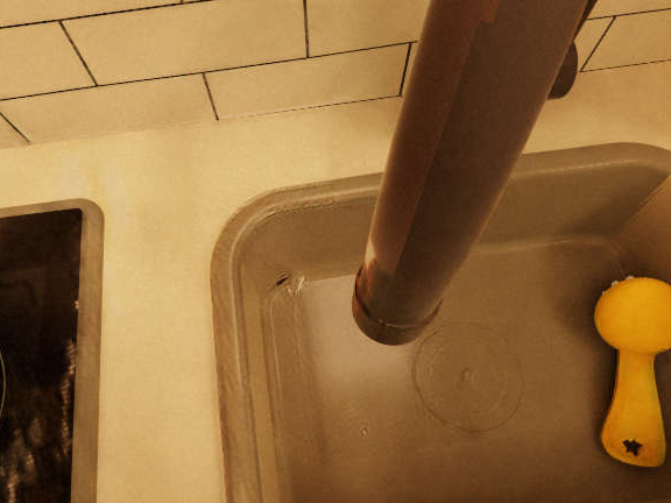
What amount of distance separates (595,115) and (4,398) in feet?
1.011

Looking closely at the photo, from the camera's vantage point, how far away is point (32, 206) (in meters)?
0.232

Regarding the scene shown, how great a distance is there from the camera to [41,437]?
0.625ft

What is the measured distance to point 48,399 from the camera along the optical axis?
196 millimetres

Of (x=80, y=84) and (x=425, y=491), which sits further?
(x=425, y=491)

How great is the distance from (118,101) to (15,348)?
0.403 feet

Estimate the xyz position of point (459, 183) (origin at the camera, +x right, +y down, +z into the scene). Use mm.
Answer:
(19, -10, 78)

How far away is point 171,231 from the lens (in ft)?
0.768

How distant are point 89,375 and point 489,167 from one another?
0.616ft

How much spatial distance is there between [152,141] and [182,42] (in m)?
0.061

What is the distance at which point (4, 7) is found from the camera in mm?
183

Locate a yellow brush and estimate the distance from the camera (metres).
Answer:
[634,331], 0.260 metres

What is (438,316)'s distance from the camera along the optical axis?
0.284 m

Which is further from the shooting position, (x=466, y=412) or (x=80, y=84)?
(x=466, y=412)

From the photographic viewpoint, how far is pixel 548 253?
30.2 centimetres

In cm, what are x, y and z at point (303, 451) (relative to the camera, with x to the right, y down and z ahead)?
(-1.6, 10.1, 25.2)

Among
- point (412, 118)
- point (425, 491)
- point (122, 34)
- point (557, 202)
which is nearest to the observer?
point (412, 118)

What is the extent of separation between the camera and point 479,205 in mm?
82
